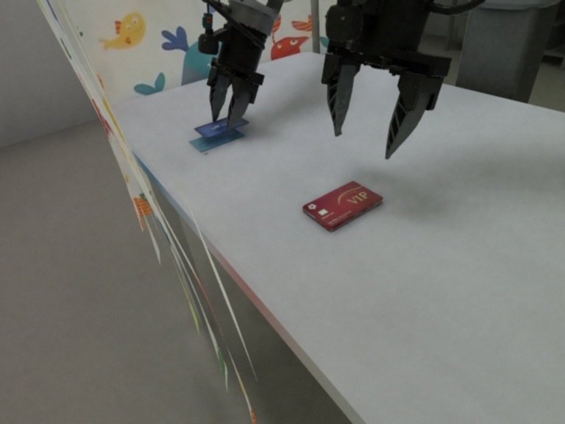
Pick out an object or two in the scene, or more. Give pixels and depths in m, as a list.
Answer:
- red card [351,199]: 0.448 m
- blue card [217,128]: 0.631 m

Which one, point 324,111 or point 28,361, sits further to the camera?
point 28,361

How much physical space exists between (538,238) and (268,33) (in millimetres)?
469

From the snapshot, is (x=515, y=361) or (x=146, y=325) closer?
(x=515, y=361)

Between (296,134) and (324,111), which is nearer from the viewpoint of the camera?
(296,134)

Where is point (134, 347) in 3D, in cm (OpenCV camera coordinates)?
(-47.9, 44.0, 117.8)

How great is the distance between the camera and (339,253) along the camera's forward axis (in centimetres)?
38.6

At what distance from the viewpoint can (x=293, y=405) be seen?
985 mm

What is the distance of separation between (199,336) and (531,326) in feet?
3.473

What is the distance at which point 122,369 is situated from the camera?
1.122 meters

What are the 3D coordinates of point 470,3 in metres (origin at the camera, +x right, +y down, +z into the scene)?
(0.159, -0.176, 0.307)

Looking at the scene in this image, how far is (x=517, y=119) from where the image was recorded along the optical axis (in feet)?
1.937

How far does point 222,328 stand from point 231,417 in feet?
0.942

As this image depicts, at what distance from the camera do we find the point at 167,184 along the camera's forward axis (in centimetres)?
53.4

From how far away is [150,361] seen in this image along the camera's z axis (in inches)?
44.60

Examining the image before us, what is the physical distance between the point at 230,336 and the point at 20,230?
128.6 cm

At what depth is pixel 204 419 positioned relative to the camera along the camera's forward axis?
979 millimetres

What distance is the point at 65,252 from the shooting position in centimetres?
159.7
